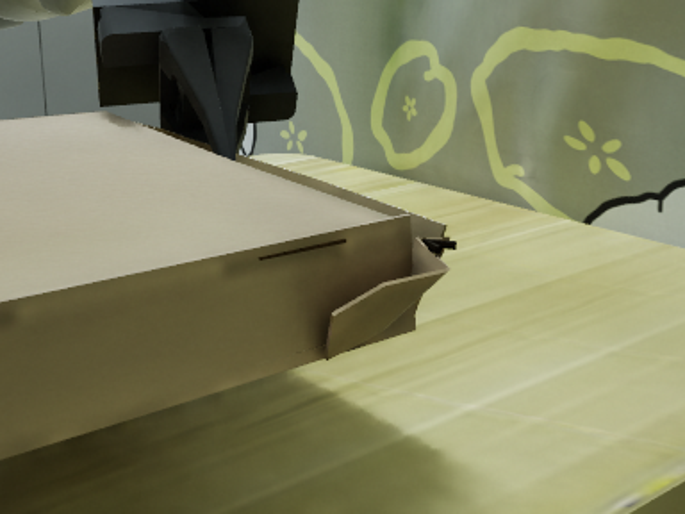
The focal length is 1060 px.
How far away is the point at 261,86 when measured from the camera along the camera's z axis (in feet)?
1.812

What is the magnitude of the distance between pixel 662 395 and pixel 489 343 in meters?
0.094

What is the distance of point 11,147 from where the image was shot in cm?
46.2

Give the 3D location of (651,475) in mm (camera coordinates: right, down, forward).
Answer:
(120, 85, 413)

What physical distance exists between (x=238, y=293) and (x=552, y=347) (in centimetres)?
24.7

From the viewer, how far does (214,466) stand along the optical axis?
41.8 cm

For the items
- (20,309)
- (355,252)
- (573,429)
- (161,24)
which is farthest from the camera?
(161,24)

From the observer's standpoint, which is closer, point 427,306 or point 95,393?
point 95,393

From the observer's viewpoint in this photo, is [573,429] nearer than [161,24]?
Yes

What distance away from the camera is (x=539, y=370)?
510mm

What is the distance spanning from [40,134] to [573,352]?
0.915 ft

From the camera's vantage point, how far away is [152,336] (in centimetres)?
32.0

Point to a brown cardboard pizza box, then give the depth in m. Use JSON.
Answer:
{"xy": [20, 309], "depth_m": 0.289}

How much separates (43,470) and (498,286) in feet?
1.004

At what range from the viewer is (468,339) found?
1.794 feet

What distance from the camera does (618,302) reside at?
1.974 feet

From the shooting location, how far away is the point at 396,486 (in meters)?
0.404

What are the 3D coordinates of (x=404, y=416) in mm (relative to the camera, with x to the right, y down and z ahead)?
(27, 69, 461)
